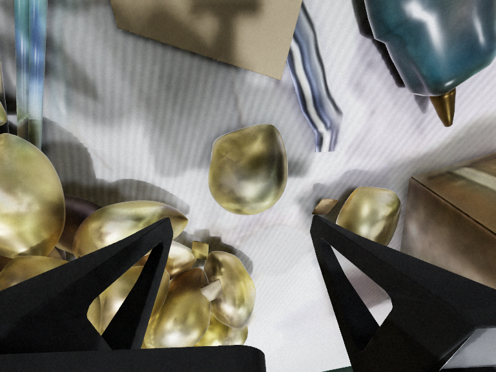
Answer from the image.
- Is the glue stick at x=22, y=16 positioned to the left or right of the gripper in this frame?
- In this image, the glue stick at x=22, y=16 sits on the gripper's left.
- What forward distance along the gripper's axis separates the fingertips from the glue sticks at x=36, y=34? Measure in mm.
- In the gripper's forward direction, the gap from the tips to the glue sticks at x=36, y=34 measures 63 mm.
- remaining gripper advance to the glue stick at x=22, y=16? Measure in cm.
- To be level with the glue stick at x=22, y=16, the gripper must still advance 6.3 cm.
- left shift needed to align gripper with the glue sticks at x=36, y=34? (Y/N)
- Y.
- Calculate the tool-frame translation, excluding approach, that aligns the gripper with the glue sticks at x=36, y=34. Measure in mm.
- The alignment correction needed for the glue sticks at x=36, y=34 in the tool frame is 129 mm to the left and 105 mm up.
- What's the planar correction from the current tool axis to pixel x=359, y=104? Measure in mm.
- The sideways and vertical offset from the gripper's axis to pixel x=359, y=104 is 96 mm to the right and 63 mm up.
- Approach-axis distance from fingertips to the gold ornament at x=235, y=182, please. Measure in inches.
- The gold ornament at x=235, y=182 lies ahead of the gripper tips, along the gripper axis, by 1.6 in.
